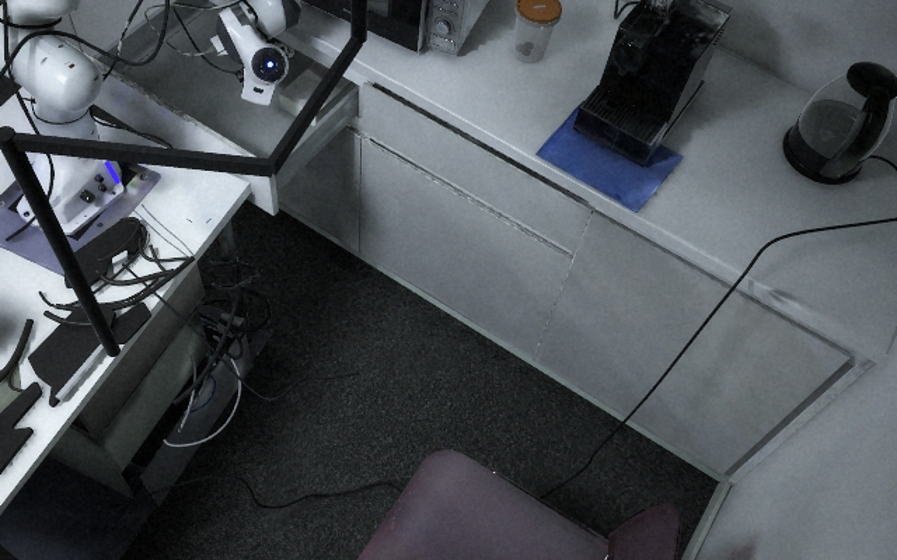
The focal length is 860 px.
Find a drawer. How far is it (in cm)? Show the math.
Position in the image: (477, 164)
Edges: (363, 105), (584, 229)
Apparent span = √((584 − 363)² + (229 − 105)²) = 253 px
Actual span ≈ 59.6 cm
Distance from the camera = focal length × actual span ÷ apparent span = 860 × 59.6 ÷ 253 = 202.6 cm
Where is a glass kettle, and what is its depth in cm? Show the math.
Position in the image: (840, 108)
Edges: (805, 176), (884, 66)
Apparent span = √((884 − 805)² + (176 − 66)²) = 135 px
Actual span ≈ 26.3 cm
Distance from the camera = focal length × actual span ÷ apparent span = 860 × 26.3 ÷ 135 = 167.5 cm
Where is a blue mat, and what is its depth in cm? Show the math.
Position in the image: (596, 172)
Edges: (559, 126), (660, 184)
Apparent span = √((660 − 559)² + (184 − 126)²) = 116 px
Actual span ≈ 24.9 cm
Distance from the camera = focal length × actual span ÷ apparent span = 860 × 24.9 ÷ 116 = 184.6 cm
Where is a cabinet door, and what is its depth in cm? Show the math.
Position in the image: (519, 283)
Edges: (360, 196), (553, 307)
Apparent span = √((553 − 360)² + (307 − 196)²) = 223 px
Actual span ≈ 59.7 cm
Distance from the camera = focal length × actual span ÷ apparent span = 860 × 59.7 ÷ 223 = 230.2 cm
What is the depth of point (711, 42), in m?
1.687
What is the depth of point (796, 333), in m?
1.723
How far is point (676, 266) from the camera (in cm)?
178.5
